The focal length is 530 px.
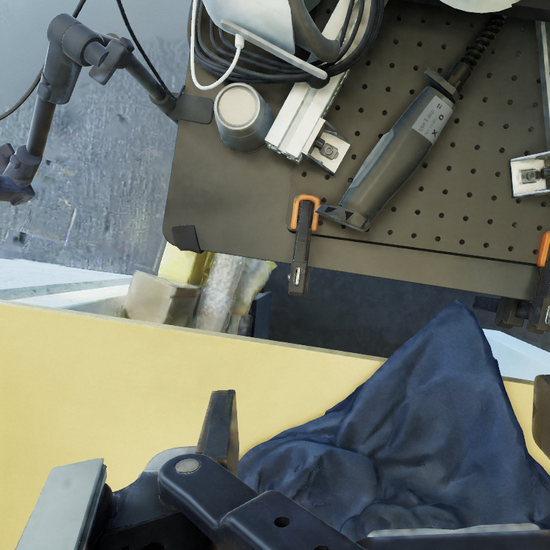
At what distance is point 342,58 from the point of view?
1.747ft

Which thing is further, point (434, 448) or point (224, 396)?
point (434, 448)

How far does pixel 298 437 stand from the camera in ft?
1.941

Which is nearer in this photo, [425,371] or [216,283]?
[425,371]

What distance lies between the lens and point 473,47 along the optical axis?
538 mm

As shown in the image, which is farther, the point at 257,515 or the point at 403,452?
the point at 403,452

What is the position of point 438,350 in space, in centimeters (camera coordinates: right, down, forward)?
(17.9, 8.2, 57.5)

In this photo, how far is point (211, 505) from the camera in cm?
9.5

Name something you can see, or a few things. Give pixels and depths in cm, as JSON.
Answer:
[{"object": "cup", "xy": [233, 108], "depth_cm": 52.8}]

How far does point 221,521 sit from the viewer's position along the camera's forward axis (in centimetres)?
8.9

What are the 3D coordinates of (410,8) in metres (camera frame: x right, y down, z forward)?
(0.145, -0.284, 0.562)

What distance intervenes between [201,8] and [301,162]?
0.648 ft

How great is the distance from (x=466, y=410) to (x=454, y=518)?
0.116 meters

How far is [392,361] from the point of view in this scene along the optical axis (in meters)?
0.580

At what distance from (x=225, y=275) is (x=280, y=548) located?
3.109 ft

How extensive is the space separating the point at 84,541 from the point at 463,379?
54.6 cm

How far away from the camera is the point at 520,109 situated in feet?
1.820

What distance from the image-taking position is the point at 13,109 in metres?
0.424
